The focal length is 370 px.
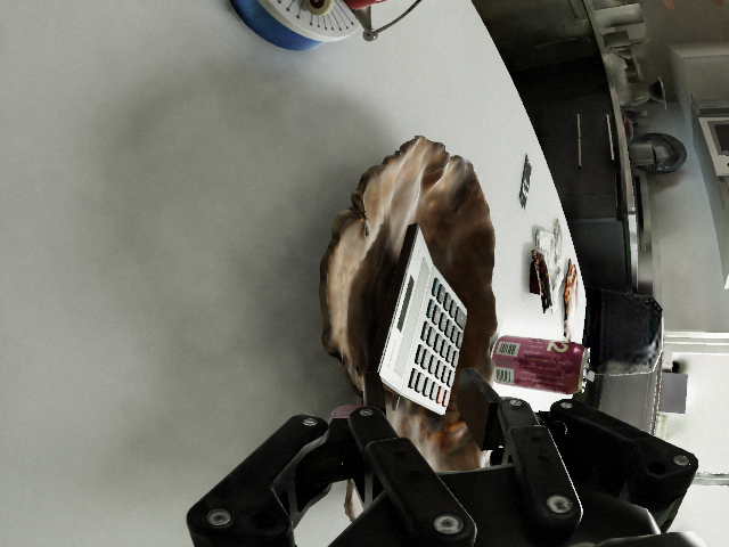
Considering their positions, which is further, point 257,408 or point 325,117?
point 325,117

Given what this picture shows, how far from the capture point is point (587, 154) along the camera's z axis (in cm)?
145.7

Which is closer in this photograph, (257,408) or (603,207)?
(257,408)

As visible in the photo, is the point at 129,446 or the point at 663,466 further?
the point at 129,446

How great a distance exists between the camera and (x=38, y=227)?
0.387 feet

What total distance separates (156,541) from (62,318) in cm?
13.3

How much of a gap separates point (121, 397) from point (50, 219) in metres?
0.089

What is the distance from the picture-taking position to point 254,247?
20.5 centimetres

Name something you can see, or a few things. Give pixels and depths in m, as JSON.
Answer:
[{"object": "soda can", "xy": [554, 365], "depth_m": 0.386}, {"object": "small packet", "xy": [540, 272], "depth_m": 0.549}, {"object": "orange brown packet", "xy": [572, 312], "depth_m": 0.784}, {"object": "calculator", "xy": [424, 302], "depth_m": 0.265}]

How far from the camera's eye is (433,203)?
0.313 metres

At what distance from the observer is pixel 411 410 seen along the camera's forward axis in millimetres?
297

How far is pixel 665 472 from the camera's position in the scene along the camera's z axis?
66 millimetres

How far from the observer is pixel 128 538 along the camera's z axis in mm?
136

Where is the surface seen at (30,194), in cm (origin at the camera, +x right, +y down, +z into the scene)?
(-14.6, -3.4, 11.4)

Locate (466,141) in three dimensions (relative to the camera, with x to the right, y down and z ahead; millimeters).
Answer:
(118, -152, 402)

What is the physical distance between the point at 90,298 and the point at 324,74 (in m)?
0.208

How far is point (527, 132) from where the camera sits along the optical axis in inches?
23.39

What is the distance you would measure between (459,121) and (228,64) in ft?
0.929
